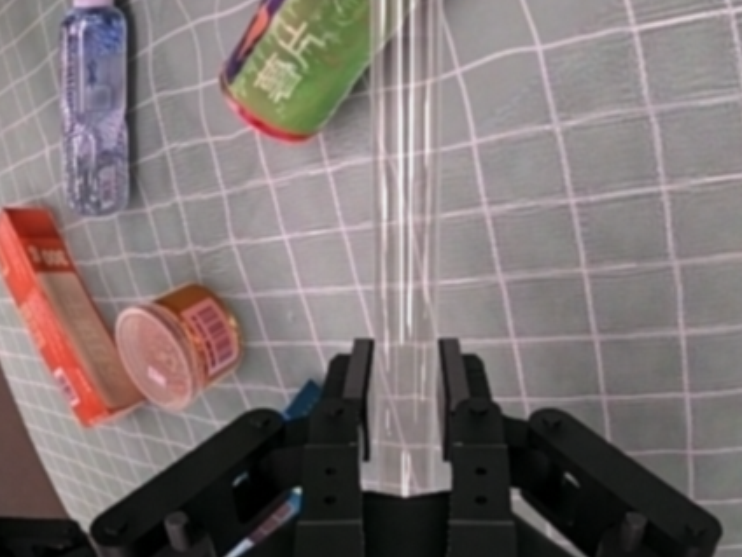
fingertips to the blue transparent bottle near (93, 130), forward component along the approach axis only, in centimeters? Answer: Estimated 24.0cm.
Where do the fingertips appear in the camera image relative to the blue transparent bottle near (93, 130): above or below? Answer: The fingertips appear below the blue transparent bottle near (93, 130) in the camera image.
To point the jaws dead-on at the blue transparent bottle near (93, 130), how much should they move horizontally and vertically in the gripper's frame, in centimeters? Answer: Shift 22.7cm to the left and 4.2cm up.
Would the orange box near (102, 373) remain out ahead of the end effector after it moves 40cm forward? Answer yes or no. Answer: No.
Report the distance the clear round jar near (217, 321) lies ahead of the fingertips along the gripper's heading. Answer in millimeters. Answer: About 219mm, forward only.
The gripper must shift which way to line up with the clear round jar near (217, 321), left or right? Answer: Left for the clear round jar near (217, 321).
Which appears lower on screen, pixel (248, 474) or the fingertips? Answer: Pixel (248, 474) is lower in the shot.
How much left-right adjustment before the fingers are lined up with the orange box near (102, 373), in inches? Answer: I'd say 11.2in to the left.
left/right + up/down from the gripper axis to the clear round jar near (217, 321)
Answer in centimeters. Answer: Move 13.6cm to the left and 9.4cm down.
